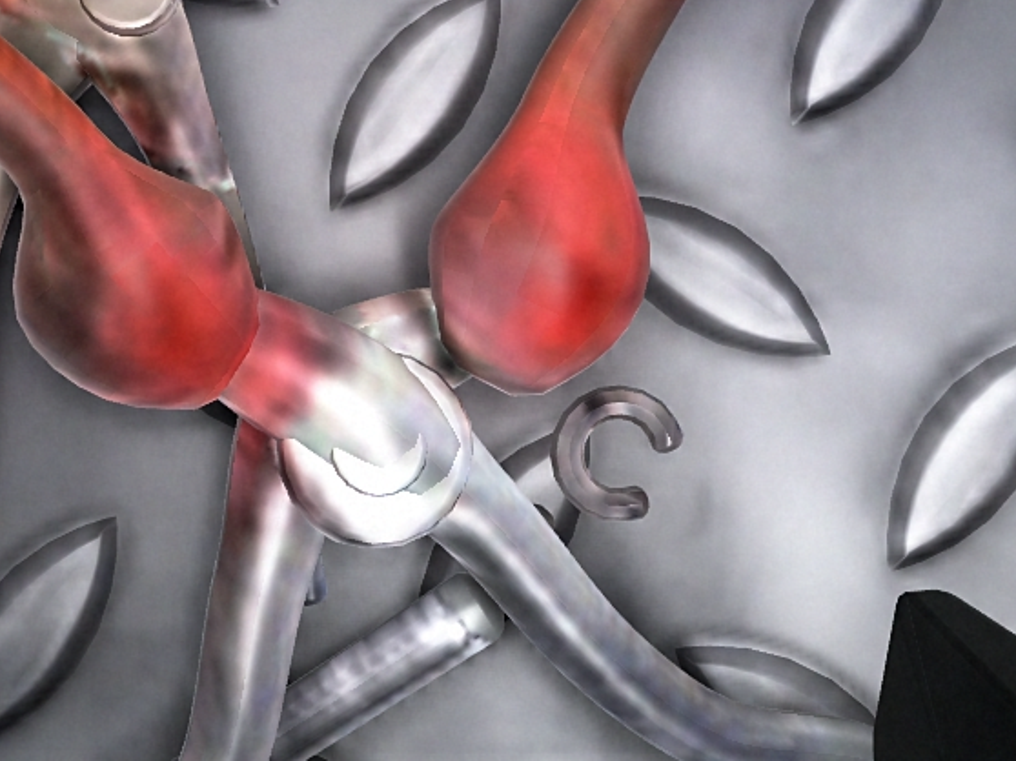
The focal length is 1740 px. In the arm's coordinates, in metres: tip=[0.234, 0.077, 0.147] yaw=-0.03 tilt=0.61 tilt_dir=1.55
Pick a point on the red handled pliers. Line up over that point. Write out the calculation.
Red handled pliers: at (164, 319)
Spot straight below the gripper: (338, 590)
Gap right in the image ≈ -0.014 m
Gap up in the image ≈ 0.026 m
Image right, in the arm's axes = (cos(yaw), sin(yaw)) = (cos(-0.03), sin(-0.03)) = (1.000, -0.030)
Image up, in the arm's axes = (-sin(yaw), cos(yaw)) = (0.030, 1.000)
Move = gap right × image right + gap up × image up = -0.014 × (1.000, -0.030) + 0.026 × (0.030, 1.000) = (-0.013, 0.026) m
New position = tip + move = (0.234, 0.077) + (-0.013, 0.026) = (0.221, 0.103) m
Distance to move = √((-0.013)² + 0.026²) = 0.029 m
Already lined up (within 0.02 m)? 0.029 ≥ 0.02, so no
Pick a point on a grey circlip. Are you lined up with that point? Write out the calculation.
Grey circlip: at (607, 401)
Spot straight below the gripper: (338, 590)
Gap right in the image ≈ 0.027 m
Gap up in the image ≈ 0.018 m
Image right, in the arm's axes = (cos(yaw), sin(yaw)) = (cos(-0.03), sin(-0.03)) = (1.000, -0.030)
Image up, in the arm's axes = (-sin(yaw), cos(yaw)) = (0.030, 1.000)
Move = gap right × image right + gap up × image up = 0.027 × (1.000, -0.030) + 0.018 × (0.030, 1.000) = (0.028, 0.017) m
New position = tip + move = (0.234, 0.077) + (0.028, 0.017) = (0.262, 0.094) m
Distance to move = √(0.028² + 0.017²) = 0.033 m
Lined up (within 0.02 m)? 0.033 ≥ 0.02, so no
